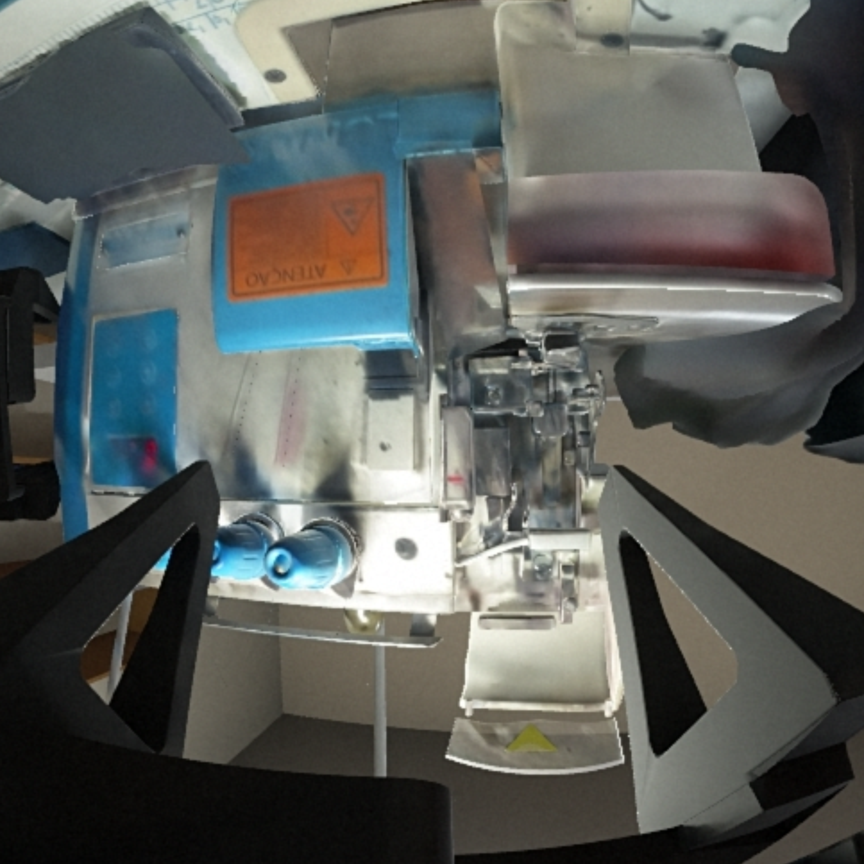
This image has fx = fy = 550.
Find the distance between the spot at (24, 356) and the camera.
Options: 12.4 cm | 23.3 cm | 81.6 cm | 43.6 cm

23.3 cm

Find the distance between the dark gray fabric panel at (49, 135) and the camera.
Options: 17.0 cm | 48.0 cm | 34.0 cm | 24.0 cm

17.0 cm

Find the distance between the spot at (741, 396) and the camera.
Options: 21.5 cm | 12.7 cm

21.5 cm

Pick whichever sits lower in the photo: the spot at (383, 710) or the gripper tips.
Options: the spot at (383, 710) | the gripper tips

the spot at (383, 710)

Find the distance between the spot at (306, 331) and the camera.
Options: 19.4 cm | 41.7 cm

19.4 cm

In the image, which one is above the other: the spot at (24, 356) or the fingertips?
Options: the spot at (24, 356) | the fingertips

the spot at (24, 356)

